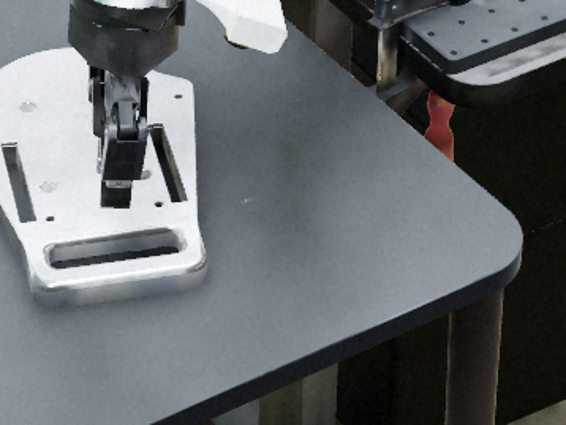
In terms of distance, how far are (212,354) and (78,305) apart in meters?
0.109

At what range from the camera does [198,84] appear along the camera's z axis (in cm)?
211.2

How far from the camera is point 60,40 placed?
2155 mm

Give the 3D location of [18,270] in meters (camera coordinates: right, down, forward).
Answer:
(-0.191, 0.042, 1.932)

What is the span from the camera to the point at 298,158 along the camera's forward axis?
2.040 metres

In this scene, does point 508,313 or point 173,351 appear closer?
point 173,351

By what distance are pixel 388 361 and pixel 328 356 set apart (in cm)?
86.9

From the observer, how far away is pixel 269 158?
2039 mm

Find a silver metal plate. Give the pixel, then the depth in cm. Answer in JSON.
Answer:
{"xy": [37, 124], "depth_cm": 203.4}

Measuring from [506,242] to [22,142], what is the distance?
1.215ft

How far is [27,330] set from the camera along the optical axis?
1.881 meters

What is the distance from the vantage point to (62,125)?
6.669ft

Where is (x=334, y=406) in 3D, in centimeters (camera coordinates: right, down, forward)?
(5.2, 19.7, 272.0)

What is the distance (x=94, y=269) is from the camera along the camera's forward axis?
1902 mm

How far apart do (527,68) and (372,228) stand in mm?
223

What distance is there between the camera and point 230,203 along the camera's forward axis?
1.997m

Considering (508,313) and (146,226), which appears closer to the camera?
(146,226)
